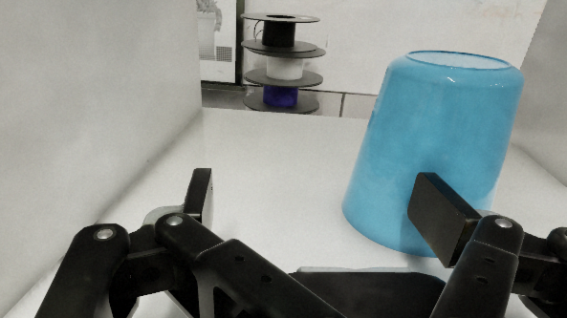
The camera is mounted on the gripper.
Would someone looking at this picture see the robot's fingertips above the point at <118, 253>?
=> Yes
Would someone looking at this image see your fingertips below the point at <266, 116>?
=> Yes
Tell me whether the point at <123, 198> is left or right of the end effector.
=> Left
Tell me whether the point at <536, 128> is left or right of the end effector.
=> Right
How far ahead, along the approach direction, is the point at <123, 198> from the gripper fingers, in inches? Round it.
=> Roughly 2 inches
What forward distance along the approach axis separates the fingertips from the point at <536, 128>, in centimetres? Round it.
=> Roughly 12 centimetres
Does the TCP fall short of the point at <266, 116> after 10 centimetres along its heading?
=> Yes
